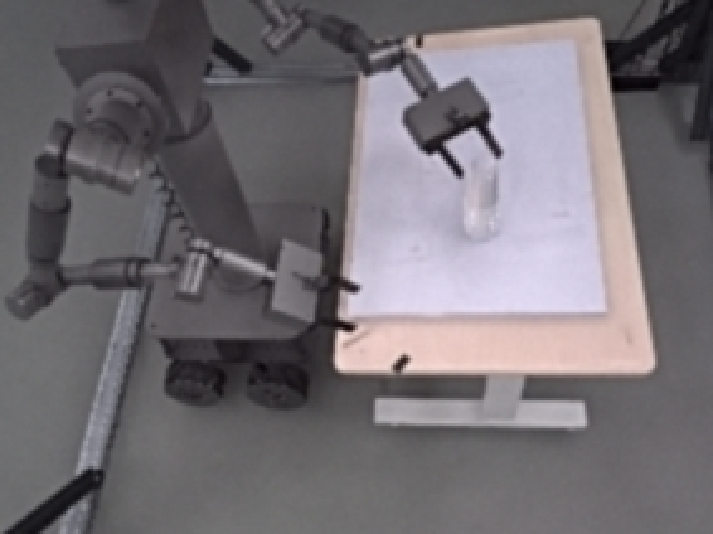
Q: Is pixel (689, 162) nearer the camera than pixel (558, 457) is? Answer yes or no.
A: no
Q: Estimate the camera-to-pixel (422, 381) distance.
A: 197 centimetres
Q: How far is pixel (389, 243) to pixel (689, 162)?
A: 134 centimetres
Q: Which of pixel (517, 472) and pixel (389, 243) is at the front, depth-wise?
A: pixel (389, 243)
